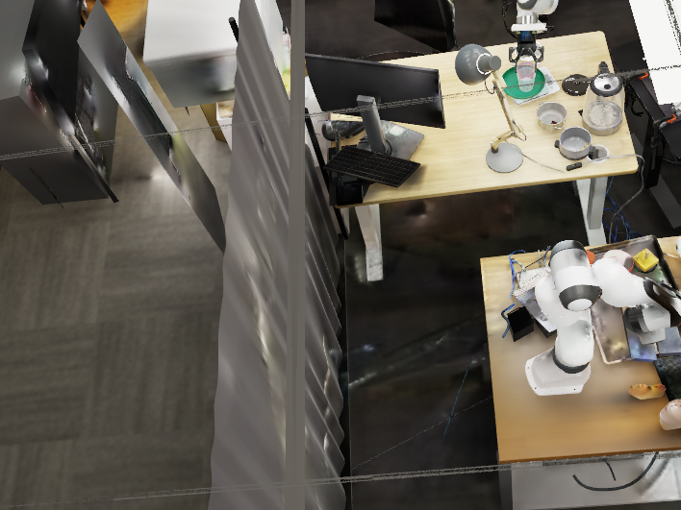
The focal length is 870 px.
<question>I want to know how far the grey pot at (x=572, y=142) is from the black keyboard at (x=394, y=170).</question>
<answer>0.72 m</answer>
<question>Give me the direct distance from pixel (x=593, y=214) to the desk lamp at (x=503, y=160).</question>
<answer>0.76 m</answer>
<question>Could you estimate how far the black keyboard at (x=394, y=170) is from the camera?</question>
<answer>3.51 m</answer>
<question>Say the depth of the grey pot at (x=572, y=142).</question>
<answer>3.46 m</answer>
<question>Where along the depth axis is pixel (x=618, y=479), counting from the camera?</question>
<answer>3.48 m</answer>
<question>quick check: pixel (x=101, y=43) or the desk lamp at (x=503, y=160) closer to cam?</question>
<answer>pixel (x=101, y=43)</answer>
